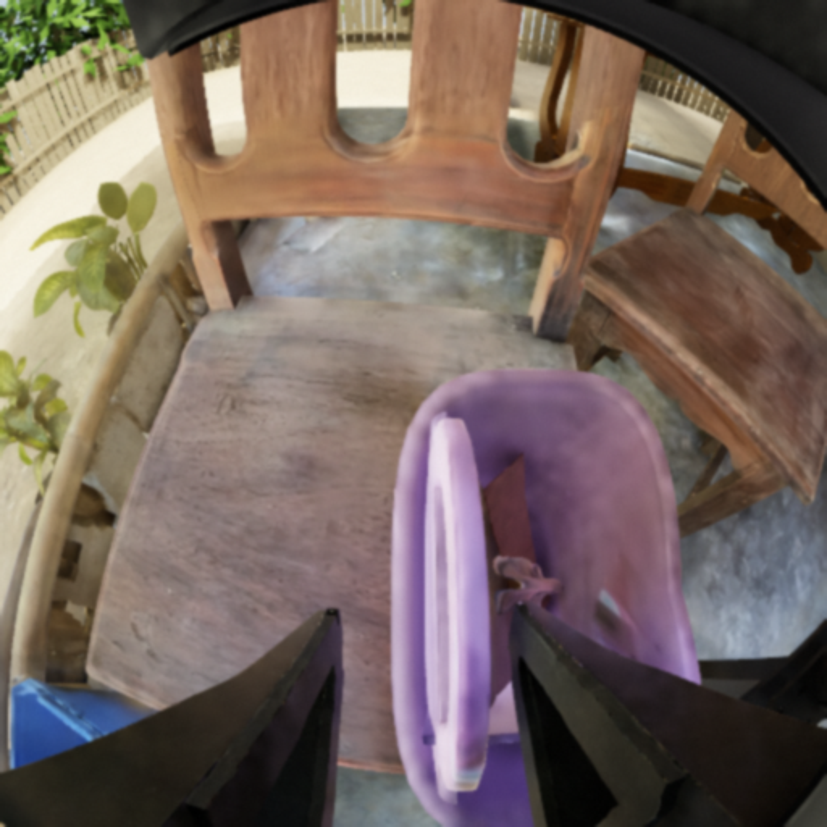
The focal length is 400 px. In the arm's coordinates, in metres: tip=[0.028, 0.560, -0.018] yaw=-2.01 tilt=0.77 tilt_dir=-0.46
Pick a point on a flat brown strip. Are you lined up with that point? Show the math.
Flat brown strip: pixel (509, 535)
Where the gripper would land, going straight down: (418, 625)
Offset right in the image ≈ 0.059 m
Offset up in the image ≈ 0.052 m
Image right, in the arm's axes = (cos(yaw), sin(yaw)) = (cos(-2.01), sin(-2.01)) = (-0.425, -0.905)
Image up, in the arm's axes = (-sin(yaw), cos(yaw)) = (0.905, -0.425)
Move = offset right × image right + offset up × image up = 0.059 × (-0.425, -0.905) + 0.052 × (0.905, -0.425) = (0.022, -0.075) m
Target = tip + move = (0.028, 0.560) + (0.022, -0.075) = (0.050, 0.485) m
Length of the move = √(0.022² + (-0.075)²) = 0.078 m
Lined up (within 0.02 m)? 0.078 ≥ 0.02, so no
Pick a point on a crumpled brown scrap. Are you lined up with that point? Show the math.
Crumpled brown scrap: pixel (522, 569)
Where the gripper would land, going straight down: (418, 625)
Offset right in the image ≈ 0.071 m
Offset up in the image ≈ 0.032 m
Image right, in the arm's axes = (cos(yaw), sin(yaw)) = (cos(-2.01), sin(-2.01)) = (-0.425, -0.905)
Image up, in the arm's axes = (-sin(yaw), cos(yaw)) = (0.905, -0.425)
Move = offset right × image right + offset up × image up = 0.071 × (-0.425, -0.905) + 0.032 × (0.905, -0.425) = (-0.001, -0.078) m
Target = tip + move = (0.028, 0.560) + (-0.001, -0.078) = (0.027, 0.482) m
Length of the move = √((-0.001)² + (-0.078)²) = 0.078 m
Lined up (within 0.02 m)? 0.078 ≥ 0.02, so no
